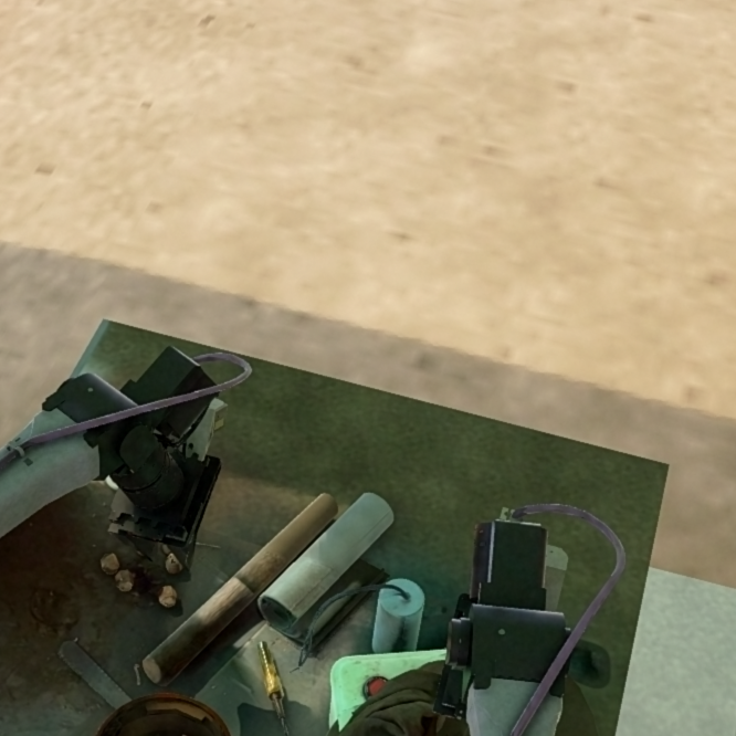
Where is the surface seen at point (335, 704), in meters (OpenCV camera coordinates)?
(-0.032, 0.333, 1.552)

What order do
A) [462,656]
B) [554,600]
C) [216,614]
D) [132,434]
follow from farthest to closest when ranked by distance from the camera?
[216,614] → [132,434] → [554,600] → [462,656]

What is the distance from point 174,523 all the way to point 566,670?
51.5 cm

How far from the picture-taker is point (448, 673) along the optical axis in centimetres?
130.6

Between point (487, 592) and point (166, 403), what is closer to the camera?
point (487, 592)

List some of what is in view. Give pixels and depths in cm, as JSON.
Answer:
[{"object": "brown wooden handle", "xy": [284, 547], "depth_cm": 175.8}, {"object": "grey pipe", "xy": [339, 553], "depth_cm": 174.4}, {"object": "grey blade", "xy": [90, 672], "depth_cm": 166.3}]

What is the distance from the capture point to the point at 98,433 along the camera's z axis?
4.418 feet

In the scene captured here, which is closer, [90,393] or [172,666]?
[90,393]

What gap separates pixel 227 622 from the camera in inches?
66.95

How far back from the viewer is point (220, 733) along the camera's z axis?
4.920ft

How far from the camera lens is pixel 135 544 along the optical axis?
5.129 ft

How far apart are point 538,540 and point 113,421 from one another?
15.70 inches

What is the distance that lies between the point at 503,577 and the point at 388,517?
0.625 meters

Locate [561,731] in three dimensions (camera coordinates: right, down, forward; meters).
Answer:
(0.189, 0.353, 1.524)

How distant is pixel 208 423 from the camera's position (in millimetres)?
1544

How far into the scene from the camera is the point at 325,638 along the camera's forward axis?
67.54 inches

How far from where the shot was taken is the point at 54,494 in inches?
53.13

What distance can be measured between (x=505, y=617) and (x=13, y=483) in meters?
0.442
